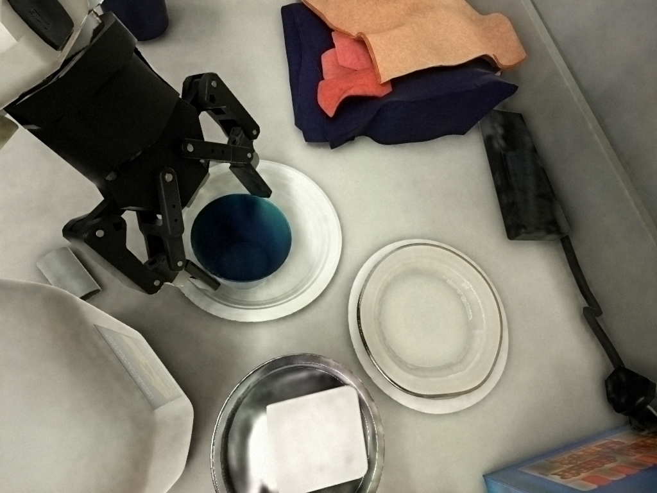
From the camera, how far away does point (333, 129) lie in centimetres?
43.8

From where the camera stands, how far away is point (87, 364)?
6.33 inches

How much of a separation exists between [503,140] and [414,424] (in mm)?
357

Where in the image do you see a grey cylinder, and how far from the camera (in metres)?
(81, 284), 0.328 metres

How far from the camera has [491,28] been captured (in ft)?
1.525

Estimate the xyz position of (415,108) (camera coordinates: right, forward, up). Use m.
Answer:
(0.095, 0.405, 0.151)

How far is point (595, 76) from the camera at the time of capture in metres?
0.412

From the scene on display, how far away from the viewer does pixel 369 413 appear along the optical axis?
0.646 feet

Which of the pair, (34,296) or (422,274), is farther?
(422,274)

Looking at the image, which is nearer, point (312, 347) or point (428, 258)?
point (312, 347)

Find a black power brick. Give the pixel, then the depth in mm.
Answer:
(529, 177), 459 mm

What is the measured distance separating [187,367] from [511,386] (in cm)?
32.6

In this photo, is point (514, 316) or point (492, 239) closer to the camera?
point (514, 316)

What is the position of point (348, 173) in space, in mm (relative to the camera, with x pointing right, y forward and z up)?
(24, 445, 88)

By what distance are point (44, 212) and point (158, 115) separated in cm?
25.2

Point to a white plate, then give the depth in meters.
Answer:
[414, 286], 0.403 meters

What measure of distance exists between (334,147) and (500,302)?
26.1cm

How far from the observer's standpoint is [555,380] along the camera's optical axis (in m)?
0.401

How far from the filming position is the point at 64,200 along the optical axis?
0.368 meters

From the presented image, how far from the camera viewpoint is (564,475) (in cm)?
30.9

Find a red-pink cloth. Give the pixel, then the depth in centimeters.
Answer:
[342,73], 45.2 centimeters
